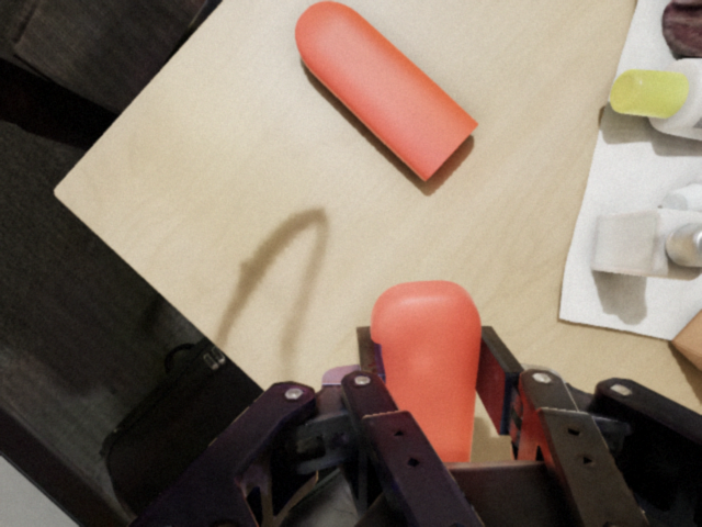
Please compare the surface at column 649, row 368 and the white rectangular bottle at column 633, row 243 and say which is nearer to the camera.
The white rectangular bottle at column 633, row 243 is closer.
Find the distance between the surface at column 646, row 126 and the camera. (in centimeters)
I'd say 24.6 cm.
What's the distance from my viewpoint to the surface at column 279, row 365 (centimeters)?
The camera is 26.0 cm from the surface at column 279, row 365.
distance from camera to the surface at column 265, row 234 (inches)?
The surface at column 265, row 234 sits about 10.1 in away.
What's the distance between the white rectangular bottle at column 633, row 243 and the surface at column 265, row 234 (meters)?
Roughly 0.189 m in a straight line.
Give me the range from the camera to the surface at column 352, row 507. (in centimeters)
Around 83.4 cm.
